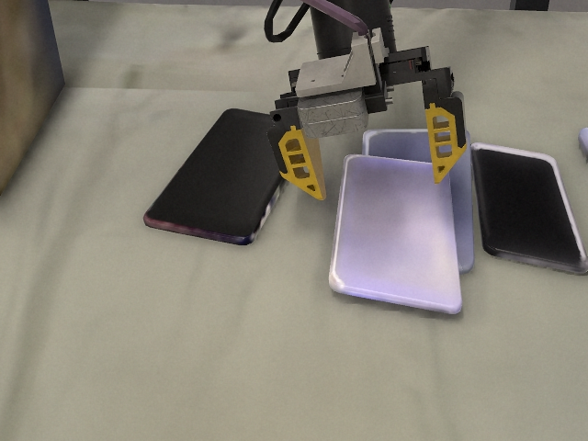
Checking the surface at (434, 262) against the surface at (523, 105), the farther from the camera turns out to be the surface at (523, 105).
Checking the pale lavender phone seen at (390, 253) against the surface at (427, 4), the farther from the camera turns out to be the surface at (427, 4).
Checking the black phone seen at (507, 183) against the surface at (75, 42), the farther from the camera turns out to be the surface at (75, 42).
